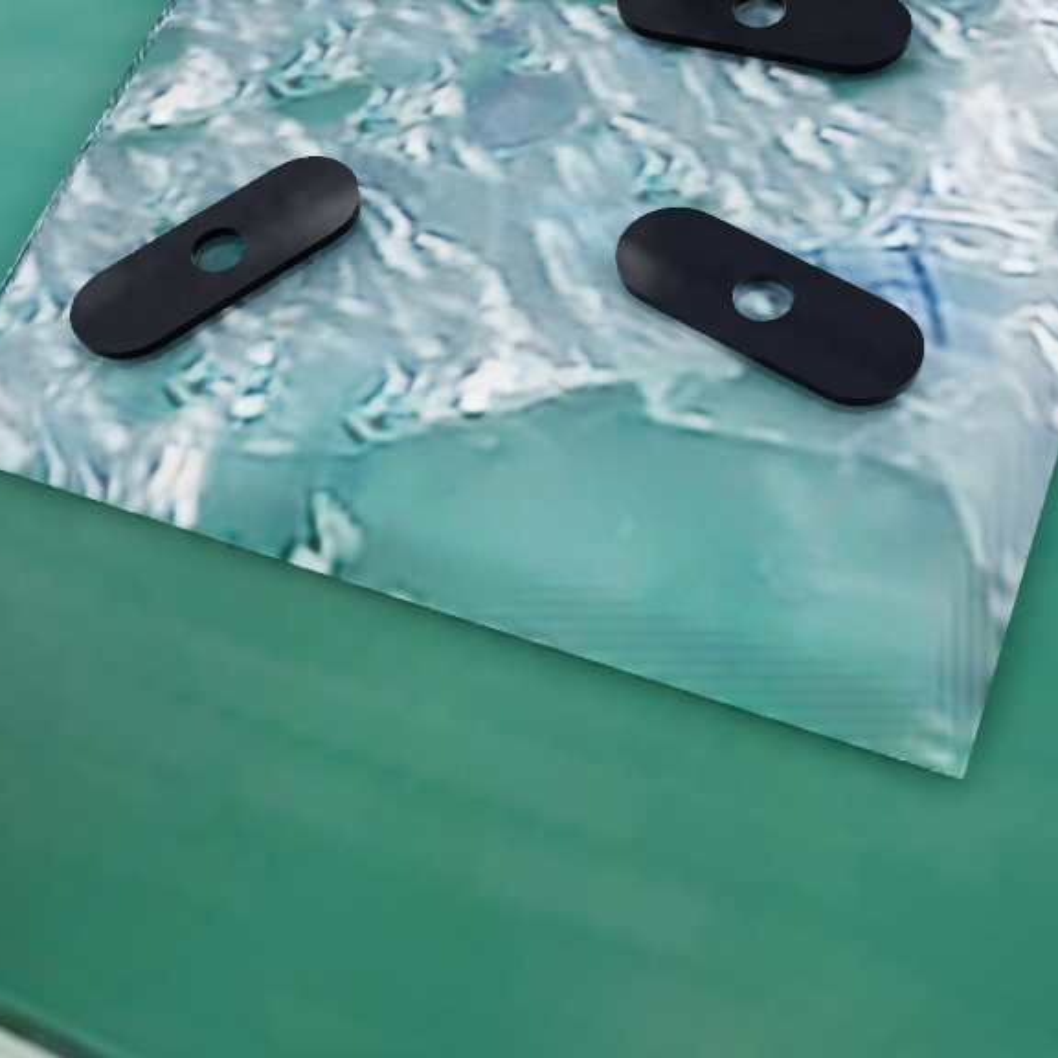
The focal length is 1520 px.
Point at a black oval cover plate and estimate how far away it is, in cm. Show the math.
Location: (684, 250)
Edges: (622, 233), (916, 380)
Size in the image = sqrt((916 - 622)^2 + (380 - 233)^2) = 329 px
True size: about 4.3 cm
Distance from the camera = focal length * true size / size in the image = 1520 * 4.3 / 329 = 19.9 cm
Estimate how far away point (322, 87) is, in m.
0.219
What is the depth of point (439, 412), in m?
0.187
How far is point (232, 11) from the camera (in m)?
0.229
